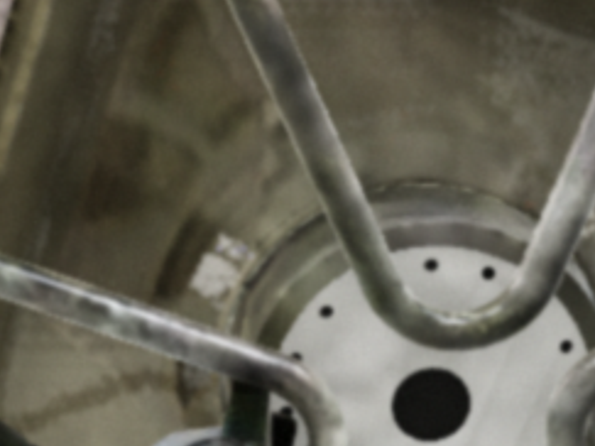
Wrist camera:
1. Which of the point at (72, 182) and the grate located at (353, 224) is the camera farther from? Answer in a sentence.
Of the point at (72, 182) and the grate located at (353, 224), the camera is farther from the point at (72, 182).
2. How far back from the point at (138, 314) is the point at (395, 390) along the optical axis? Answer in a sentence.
The point at (395, 390) is farther from the camera than the point at (138, 314) by 42 mm.
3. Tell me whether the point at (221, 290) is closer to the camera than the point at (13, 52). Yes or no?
no
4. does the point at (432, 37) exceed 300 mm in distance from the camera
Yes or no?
no
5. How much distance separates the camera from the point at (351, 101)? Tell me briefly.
The point at (351, 101) sits 190 mm from the camera.
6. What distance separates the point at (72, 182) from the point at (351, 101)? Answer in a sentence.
A straight line from the point at (72, 182) to the point at (351, 101) would be 71 mm long.
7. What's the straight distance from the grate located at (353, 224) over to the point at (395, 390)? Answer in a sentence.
In the real scene, the grate located at (353, 224) and the point at (395, 390) are separated by 61 mm, point to point.
